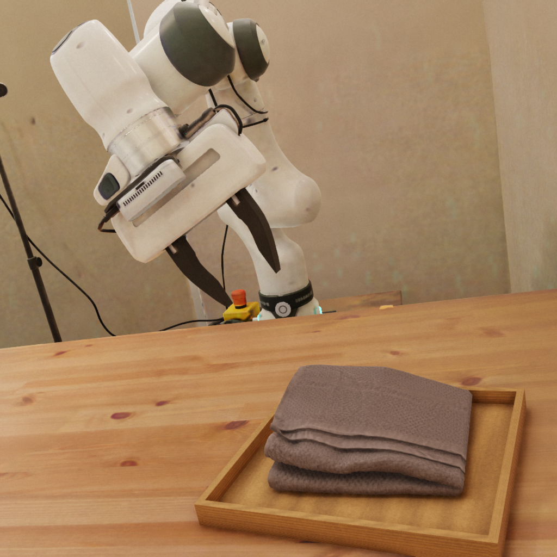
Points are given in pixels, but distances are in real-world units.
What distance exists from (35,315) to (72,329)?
0.11 meters

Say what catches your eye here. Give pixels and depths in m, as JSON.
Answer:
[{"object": "wooden tray wall", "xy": [218, 492], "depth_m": 0.669}, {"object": "towel", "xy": [327, 449], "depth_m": 0.650}]

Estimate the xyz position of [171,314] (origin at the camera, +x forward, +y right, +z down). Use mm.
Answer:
(1951, -324, 108)

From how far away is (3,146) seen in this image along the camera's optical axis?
1.72m

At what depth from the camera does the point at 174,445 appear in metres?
0.81

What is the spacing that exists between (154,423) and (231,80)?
2.052 ft

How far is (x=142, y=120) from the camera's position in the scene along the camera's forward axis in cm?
70.4

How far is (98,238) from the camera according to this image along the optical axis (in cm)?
184.2

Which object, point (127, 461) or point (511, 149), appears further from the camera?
point (511, 149)

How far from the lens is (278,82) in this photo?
1.71m

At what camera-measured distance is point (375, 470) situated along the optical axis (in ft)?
2.06

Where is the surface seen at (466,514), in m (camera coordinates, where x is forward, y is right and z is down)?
(0.577, 0.169, 0.212)

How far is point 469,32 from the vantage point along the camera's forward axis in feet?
5.16

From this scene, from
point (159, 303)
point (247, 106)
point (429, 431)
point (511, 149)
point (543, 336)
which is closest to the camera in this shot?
point (429, 431)

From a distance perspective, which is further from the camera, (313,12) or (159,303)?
(159,303)

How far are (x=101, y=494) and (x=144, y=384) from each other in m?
0.29

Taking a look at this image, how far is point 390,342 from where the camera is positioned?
0.99 meters

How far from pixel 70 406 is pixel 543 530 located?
0.70 meters
